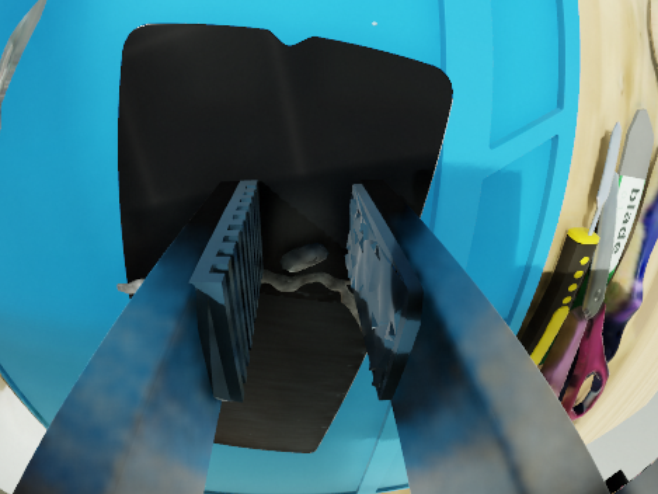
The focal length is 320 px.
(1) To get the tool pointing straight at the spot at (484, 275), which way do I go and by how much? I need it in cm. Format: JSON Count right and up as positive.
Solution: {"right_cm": 5.9, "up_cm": -1.9}
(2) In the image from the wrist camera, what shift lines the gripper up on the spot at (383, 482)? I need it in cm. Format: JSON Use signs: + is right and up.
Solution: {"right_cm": 6.3, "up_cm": -19.2}
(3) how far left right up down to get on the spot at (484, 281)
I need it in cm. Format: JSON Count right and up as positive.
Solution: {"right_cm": 6.0, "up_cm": -2.1}
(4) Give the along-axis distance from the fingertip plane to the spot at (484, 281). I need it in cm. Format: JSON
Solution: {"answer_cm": 0.5}
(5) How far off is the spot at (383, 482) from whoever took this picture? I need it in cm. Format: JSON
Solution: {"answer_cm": 16.1}
